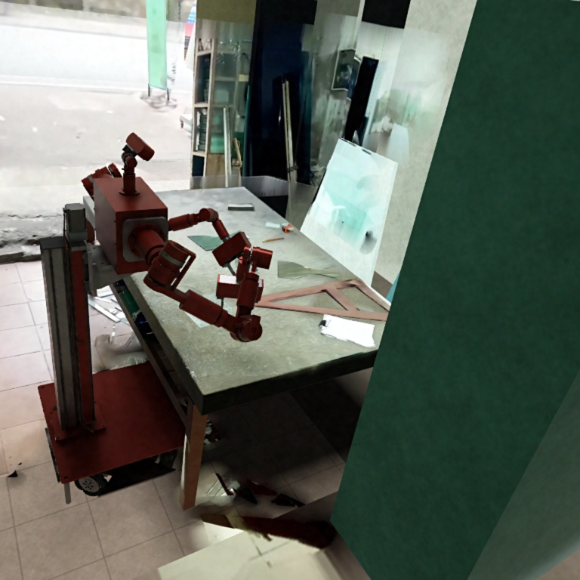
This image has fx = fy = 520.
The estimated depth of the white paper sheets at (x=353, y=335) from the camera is 222cm.
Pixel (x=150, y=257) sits 154cm from the camera.
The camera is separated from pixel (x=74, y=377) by 199cm.
